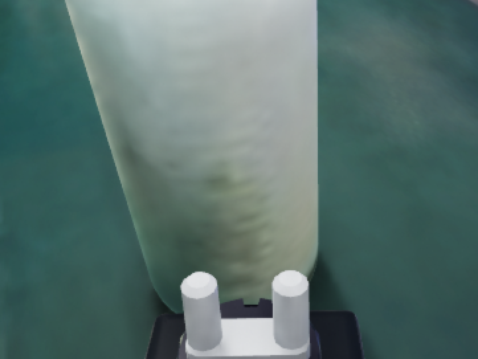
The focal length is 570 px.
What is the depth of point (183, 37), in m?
0.14
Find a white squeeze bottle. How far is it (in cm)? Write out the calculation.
Position in the image: (178, 130)
Edges: (99, 112), (317, 90)
Apparent size = √((317 - 99)² + (112 - 90)²) = 219 px
Physical size ≈ 6.8 cm
Depth = focal length × physical size / apparent size = 570 × 6.8 / 219 = 17.7 cm
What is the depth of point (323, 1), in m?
0.45
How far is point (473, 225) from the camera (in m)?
0.27
